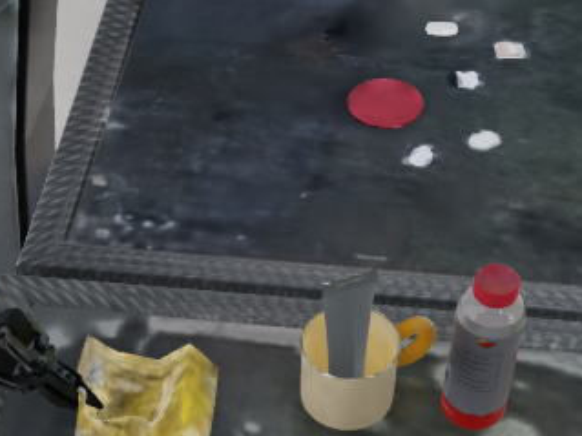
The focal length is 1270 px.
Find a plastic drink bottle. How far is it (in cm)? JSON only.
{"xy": [471, 376], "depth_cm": 113.9}
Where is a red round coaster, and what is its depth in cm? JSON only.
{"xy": [374, 101], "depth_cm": 151.5}
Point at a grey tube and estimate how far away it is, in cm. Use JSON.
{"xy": [347, 312], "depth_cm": 113.2}
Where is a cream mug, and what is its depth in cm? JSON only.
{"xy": [340, 413], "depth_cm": 118.6}
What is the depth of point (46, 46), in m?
1.608
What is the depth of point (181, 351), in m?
1.249
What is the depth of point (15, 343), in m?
1.171
